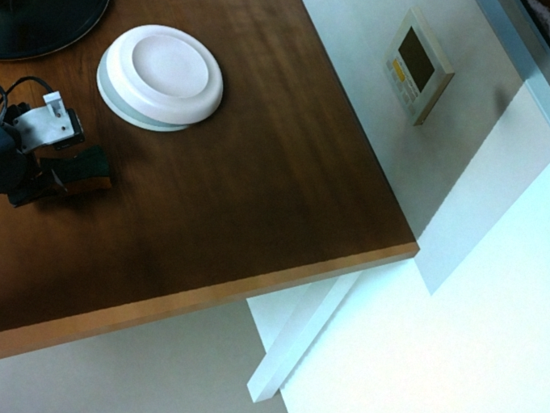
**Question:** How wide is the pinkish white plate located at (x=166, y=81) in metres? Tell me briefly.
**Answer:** I'd estimate 0.18 meters.

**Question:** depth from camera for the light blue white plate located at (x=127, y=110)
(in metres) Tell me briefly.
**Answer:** 1.36 meters, roughly.

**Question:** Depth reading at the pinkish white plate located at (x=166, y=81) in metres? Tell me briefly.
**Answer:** Around 1.38 meters.

